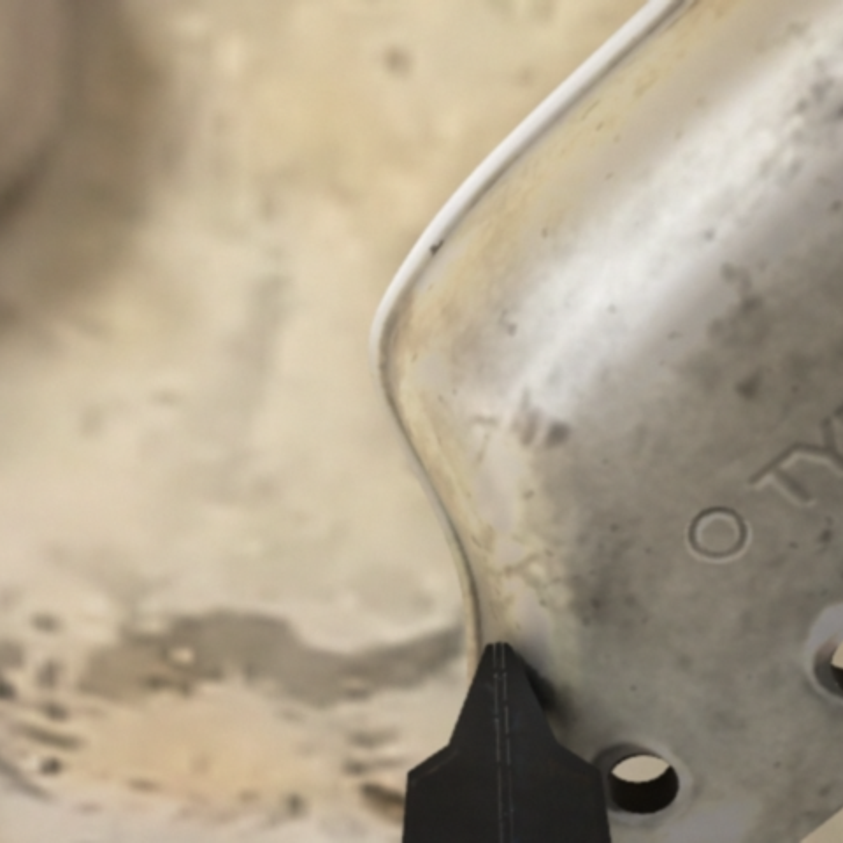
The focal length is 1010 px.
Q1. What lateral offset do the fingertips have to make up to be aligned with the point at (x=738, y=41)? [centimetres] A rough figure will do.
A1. right by 3 centimetres

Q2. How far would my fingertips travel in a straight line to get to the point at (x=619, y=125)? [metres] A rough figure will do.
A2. 0.08 metres

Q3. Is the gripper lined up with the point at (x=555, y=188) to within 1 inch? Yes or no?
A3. no

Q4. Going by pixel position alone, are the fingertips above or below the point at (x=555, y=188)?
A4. below

